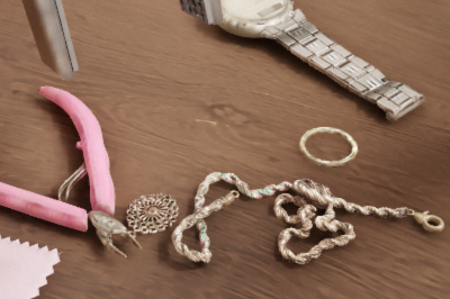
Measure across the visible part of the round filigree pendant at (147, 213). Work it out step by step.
True size: about 2.2 cm
Opposite edges: (124, 220), (178, 206)
Size in the image = sqrt((178 - 124)^2 + (220 - 206)^2) = 56 px
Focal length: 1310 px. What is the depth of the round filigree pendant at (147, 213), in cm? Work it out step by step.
Distance = focal length * true size / size in the image = 1310 * 2.2 / 56 = 51.5 cm
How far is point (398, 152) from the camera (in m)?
0.542
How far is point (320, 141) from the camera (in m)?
0.548
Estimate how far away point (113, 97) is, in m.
0.575
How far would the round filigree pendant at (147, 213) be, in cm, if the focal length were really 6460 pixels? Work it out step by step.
Distance = focal length * true size / size in the image = 6460 * 2.2 / 56 = 253.8 cm
